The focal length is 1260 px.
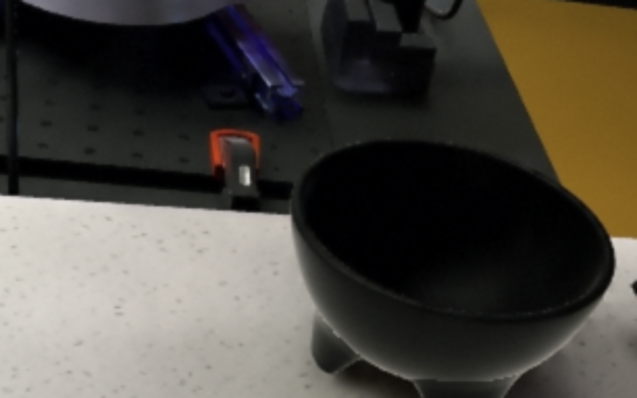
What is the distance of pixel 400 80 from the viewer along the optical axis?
84.4cm

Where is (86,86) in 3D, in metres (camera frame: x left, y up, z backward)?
(0.138, 0.067, -0.771)

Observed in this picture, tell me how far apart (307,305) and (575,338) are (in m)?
0.113

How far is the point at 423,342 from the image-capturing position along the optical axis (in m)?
0.420

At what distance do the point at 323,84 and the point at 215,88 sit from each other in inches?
3.82

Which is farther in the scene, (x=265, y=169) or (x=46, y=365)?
(x=265, y=169)

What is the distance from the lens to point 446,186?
1.691 ft

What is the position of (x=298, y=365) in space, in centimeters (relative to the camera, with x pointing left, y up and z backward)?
(0.7, -6.3, -47.5)

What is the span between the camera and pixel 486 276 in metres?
0.510

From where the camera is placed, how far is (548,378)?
49.1 centimetres

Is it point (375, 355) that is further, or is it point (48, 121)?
point (48, 121)

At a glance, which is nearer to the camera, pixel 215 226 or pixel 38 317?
pixel 38 317

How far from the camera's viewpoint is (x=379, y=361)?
0.441 m

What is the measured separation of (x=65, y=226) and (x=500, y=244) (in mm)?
179

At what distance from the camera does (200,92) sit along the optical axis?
78.5 cm

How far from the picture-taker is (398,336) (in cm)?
42.2

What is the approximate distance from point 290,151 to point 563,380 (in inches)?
11.60
